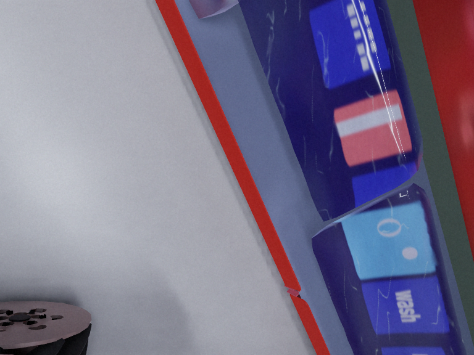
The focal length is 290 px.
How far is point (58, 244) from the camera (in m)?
0.410
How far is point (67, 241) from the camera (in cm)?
41.6
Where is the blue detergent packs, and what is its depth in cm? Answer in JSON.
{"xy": [387, 304], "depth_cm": 51.9}
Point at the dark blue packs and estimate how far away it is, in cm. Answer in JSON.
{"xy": [350, 157], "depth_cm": 38.9}
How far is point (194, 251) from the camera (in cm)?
53.1
